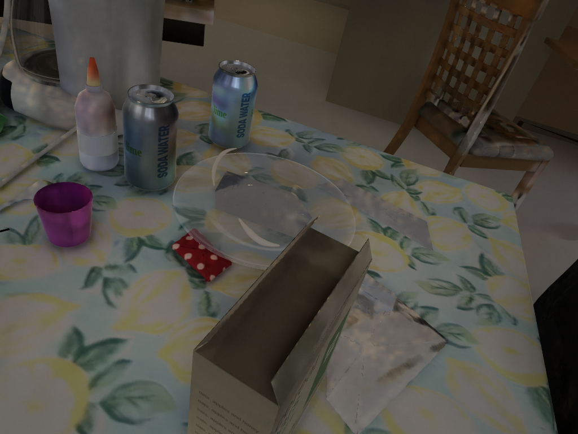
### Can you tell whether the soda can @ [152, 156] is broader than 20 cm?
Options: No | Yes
No

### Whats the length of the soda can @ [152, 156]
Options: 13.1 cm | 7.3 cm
13.1 cm

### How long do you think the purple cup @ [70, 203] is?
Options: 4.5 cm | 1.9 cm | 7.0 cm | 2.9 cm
7.0 cm

